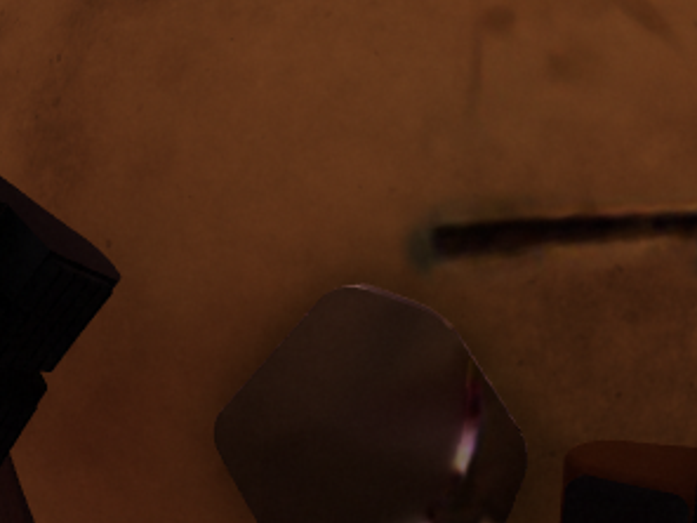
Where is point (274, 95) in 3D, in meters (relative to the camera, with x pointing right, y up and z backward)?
(-0.020, 0.042, -0.120)

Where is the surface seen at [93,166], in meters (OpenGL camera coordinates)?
(-0.075, 0.025, -0.128)

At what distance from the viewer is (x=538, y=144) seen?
10.9 cm

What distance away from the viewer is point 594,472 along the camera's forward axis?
67mm

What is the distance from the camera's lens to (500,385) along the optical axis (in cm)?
10.9

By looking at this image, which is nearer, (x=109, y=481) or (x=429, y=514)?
(x=429, y=514)

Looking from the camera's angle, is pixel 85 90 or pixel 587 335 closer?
pixel 587 335

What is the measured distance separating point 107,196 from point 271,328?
0.199ft

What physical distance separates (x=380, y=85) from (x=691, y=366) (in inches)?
4.22

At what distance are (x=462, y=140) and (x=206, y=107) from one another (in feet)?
0.22

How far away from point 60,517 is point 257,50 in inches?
6.26

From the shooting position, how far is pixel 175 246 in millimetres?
123

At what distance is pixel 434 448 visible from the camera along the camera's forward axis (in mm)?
93

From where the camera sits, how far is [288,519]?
3.83 inches

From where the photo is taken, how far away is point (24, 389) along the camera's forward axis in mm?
80

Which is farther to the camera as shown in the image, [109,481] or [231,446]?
[109,481]

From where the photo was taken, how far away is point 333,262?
0.12 m
